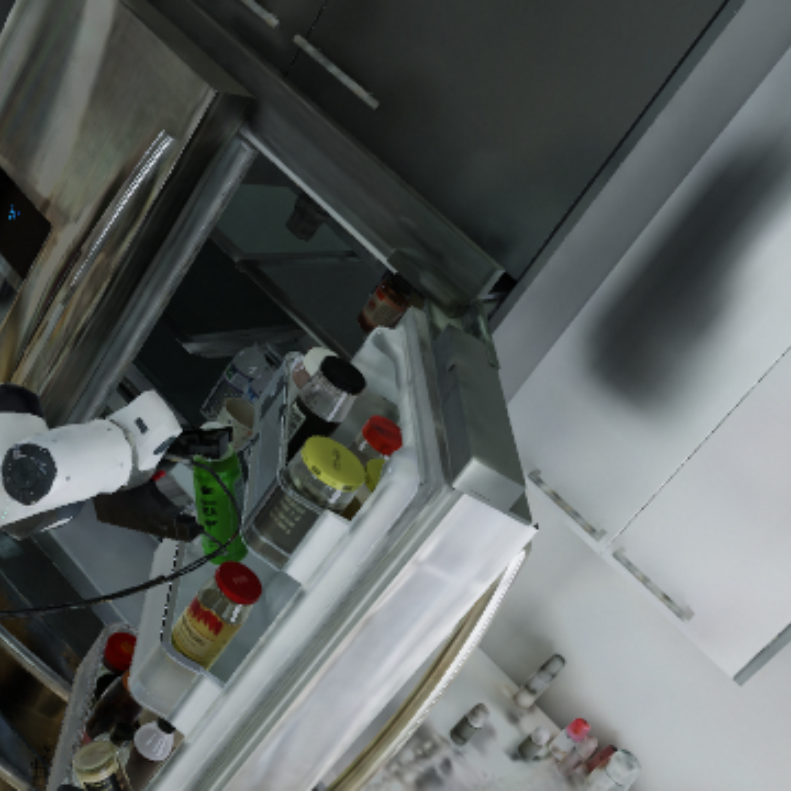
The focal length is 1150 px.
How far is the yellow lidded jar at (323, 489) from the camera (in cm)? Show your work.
Actual size ≈ 8.3 cm
Edge pixels: (287, 464), (347, 505)
Apparent size = √((347 - 287)² + (505 - 464)²) = 73 px
Depth = focal length × actual size / apparent size = 1150 × 8.3 / 73 = 130.8 cm
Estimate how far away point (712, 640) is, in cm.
198.9
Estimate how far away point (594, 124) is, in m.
1.53
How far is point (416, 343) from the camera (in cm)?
149.9
